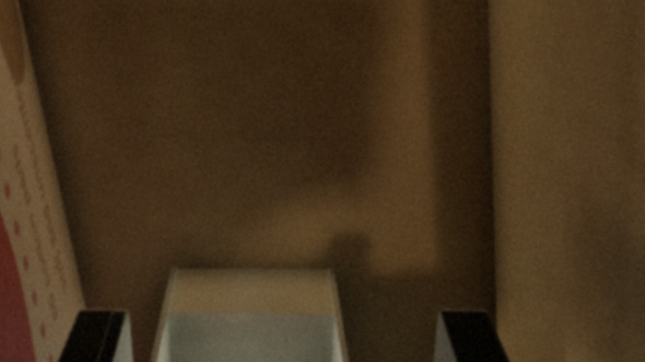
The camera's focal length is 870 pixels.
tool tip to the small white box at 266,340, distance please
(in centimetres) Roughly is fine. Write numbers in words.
four centimetres
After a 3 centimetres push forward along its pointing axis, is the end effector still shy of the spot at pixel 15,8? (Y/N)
Y
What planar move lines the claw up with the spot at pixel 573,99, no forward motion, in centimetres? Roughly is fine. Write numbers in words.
right: four centimetres, up: four centimetres
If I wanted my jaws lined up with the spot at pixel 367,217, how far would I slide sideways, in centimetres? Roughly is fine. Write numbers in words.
right: two centimetres
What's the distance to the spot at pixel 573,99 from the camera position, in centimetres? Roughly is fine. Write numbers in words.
thirteen centimetres
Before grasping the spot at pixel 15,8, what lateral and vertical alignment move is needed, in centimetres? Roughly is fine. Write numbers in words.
left: five centimetres, up: four centimetres
